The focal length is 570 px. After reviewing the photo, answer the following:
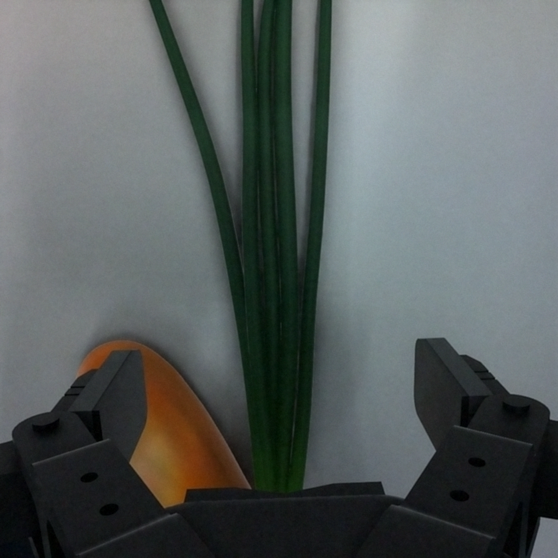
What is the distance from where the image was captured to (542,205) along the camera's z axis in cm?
23.4

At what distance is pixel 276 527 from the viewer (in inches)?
3.12

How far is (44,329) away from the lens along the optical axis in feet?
0.793

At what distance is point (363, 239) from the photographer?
0.235 meters

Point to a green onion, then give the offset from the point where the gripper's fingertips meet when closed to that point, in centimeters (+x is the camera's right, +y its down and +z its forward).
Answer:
(266,395), offset (-0.5, 2.2, 7.6)

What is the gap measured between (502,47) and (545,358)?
133 millimetres

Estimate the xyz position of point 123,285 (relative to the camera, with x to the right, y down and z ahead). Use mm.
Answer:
(-65, 3, 238)

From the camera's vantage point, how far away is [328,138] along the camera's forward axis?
0.737ft

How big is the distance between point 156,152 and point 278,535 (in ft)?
0.579

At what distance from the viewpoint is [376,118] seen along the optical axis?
8.79 inches

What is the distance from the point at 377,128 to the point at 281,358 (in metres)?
0.100

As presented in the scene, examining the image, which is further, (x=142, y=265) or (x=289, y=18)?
(x=142, y=265)

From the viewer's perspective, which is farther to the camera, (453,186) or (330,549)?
(453,186)

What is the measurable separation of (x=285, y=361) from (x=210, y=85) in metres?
0.113

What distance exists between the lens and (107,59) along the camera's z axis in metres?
0.215

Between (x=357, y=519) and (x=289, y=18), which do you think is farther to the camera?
(x=289, y=18)

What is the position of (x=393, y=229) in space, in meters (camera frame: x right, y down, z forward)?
(0.047, -0.020, 0.235)

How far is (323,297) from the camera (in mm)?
241
